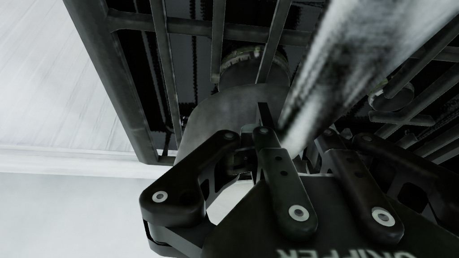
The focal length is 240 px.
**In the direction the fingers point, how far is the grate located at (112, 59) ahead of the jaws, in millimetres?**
The grate located at (112, 59): 87 millimetres.

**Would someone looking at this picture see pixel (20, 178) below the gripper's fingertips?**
Yes.

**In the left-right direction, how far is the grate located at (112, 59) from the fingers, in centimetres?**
From here, 15.2 centimetres to the left.

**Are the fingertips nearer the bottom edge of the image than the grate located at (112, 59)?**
Yes.

